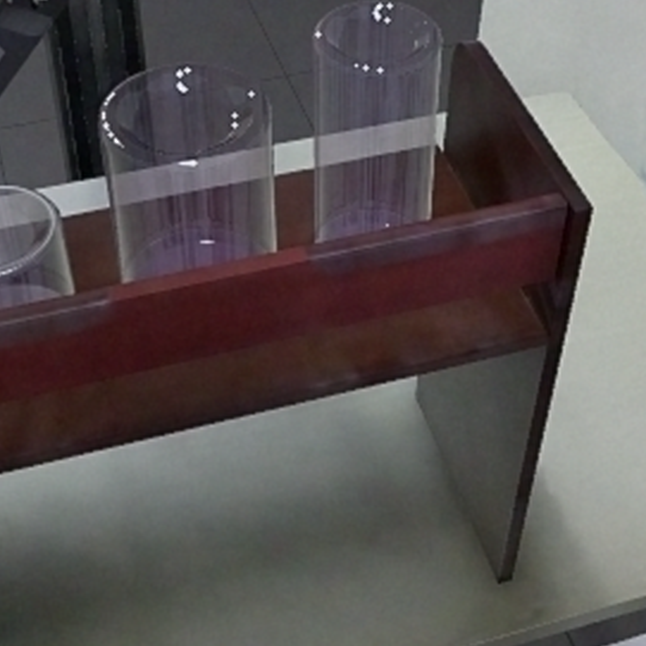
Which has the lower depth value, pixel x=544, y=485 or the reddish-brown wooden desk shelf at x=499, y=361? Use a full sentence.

Of pixel x=544, y=485 and the reddish-brown wooden desk shelf at x=499, y=361, the camera is closer to the reddish-brown wooden desk shelf at x=499, y=361.

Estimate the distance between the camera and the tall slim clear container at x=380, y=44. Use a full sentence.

The distance from the camera to the tall slim clear container at x=380, y=44 is 70.5 centimeters.

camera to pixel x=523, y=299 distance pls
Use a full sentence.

Judging by eye, pixel x=523, y=299 is 80.4 centimeters from the camera.

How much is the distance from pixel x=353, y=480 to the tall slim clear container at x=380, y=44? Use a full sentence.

The segment joining pixel x=353, y=480 and the tall slim clear container at x=380, y=44 has a length of 44.9 centimeters.

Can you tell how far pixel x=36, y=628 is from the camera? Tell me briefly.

The z-distance from the camera to pixel x=36, y=628 is 96.9 centimeters.

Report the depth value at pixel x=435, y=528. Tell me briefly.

Along the camera's viewing axis, pixel x=435, y=528 is 102.7 centimeters out.

